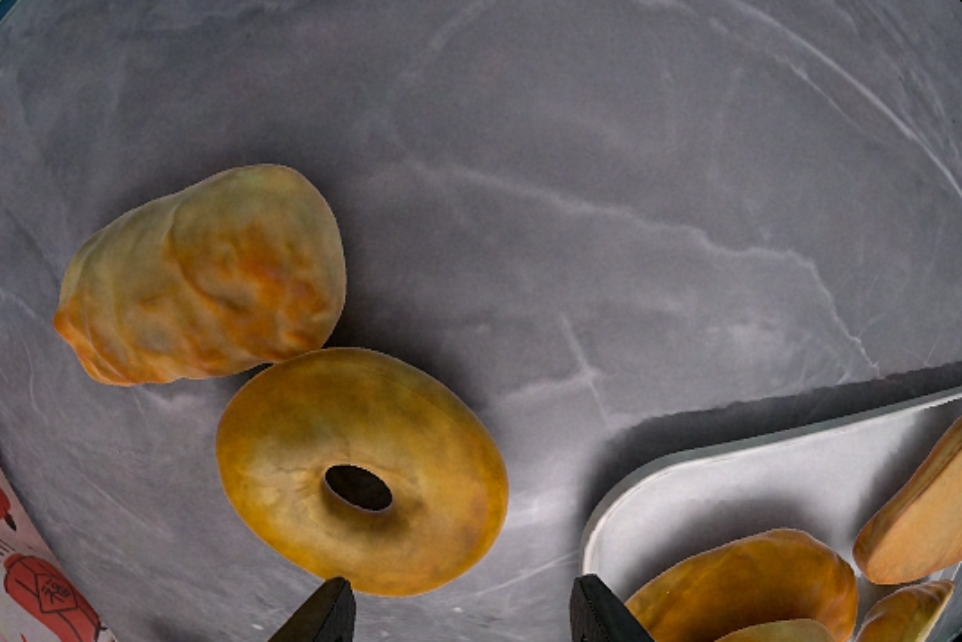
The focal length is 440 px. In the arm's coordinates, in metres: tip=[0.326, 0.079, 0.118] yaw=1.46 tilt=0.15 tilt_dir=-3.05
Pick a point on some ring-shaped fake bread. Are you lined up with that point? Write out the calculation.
Ring-shaped fake bread: pixel (428, 477)
Going straight down, the gripper lands at: (470, 515)
Gap right in the picture ≈ -0.012 m
Gap up in the picture ≈ 0.014 m
Picture right, in the arm's axes = (cos(yaw), sin(yaw)) = (cos(1.46), sin(1.46)) = (0.111, 0.994)
Picture up, in the arm's axes = (-sin(yaw), cos(yaw)) = (-0.994, 0.111)
Move = gap right * picture right + gap up * picture up = -0.012 * (0.111, 0.994) + 0.014 * (-0.994, 0.111) = (-0.015, -0.010) m
Goal = tip + move = (0.326, 0.079) + (-0.015, -0.010) = (0.311, 0.069) m
Length of the move = sqrt((-0.015)^2 + (-0.010)^2) = 0.018 m
Lined up (within 0.02 m)? 0.018 < 0.02, so yes
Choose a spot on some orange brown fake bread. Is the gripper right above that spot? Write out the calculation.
Orange brown fake bread: pixel (926, 536)
Going straight down, the gripper lands at: (470, 515)
Gap right in the picture ≈ 0.228 m
Gap up in the picture ≈ -0.036 m
Picture right, in the arm's axes = (cos(yaw), sin(yaw)) = (cos(1.46), sin(1.46)) = (0.111, 0.994)
Picture up, in the arm's axes = (-sin(yaw), cos(yaw)) = (-0.994, 0.111)
Move = gap right * picture right + gap up * picture up = 0.228 * (0.111, 0.994) + (-0.036) * (-0.994, 0.111) = (0.061, 0.223) m
Goal = tip + move = (0.326, 0.079) + (0.061, 0.223) = (0.387, 0.302) m
Length of the move = sqrt(0.061^2 + 0.223^2) = 0.231 m
Lined up (within 0.02 m)? 0.231 >= 0.02, so no
